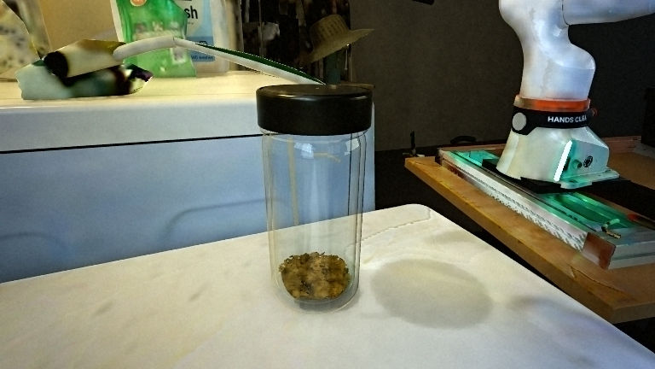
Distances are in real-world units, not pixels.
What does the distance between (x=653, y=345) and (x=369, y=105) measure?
1436 mm

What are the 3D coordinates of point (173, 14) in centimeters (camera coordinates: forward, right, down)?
(55.5, -26.1, -28.7)

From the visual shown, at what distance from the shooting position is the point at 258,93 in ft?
0.421

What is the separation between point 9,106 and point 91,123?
5.1cm

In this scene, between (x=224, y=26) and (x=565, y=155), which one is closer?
(x=565, y=155)

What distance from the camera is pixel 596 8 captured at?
519mm

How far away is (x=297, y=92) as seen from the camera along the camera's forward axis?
12.4 cm

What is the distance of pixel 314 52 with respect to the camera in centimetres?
145.7

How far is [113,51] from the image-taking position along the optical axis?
28.5 centimetres

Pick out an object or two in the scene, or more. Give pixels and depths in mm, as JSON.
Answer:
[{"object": "clear cylindrical container", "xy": [329, 194], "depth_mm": 133}, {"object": "straw hat", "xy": [328, 33], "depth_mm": 1428}, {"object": "scrub brush", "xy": [69, 69], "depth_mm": 265}, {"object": "black round cap", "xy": [354, 105], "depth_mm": 123}]

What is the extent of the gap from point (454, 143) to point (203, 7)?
0.694 metres

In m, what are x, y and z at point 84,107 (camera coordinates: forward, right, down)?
(0.254, -0.189, -0.060)

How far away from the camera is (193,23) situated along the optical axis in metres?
0.658

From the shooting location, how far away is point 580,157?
2.033 feet

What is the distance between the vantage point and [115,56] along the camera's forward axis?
28.6 centimetres

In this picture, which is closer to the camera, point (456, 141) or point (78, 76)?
point (78, 76)

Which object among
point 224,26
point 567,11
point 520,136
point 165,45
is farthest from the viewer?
point 224,26
